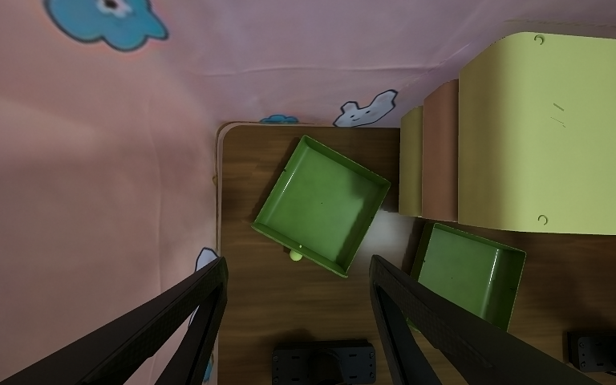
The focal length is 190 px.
Question: Does the green drawer at pixel 336,187 fit in 90 mm of space side to side? Return a boolean.
Answer: False

Question: Find the depth of the green drawer at pixel 336,187. (in mm)
Answer: Roughly 394 mm.

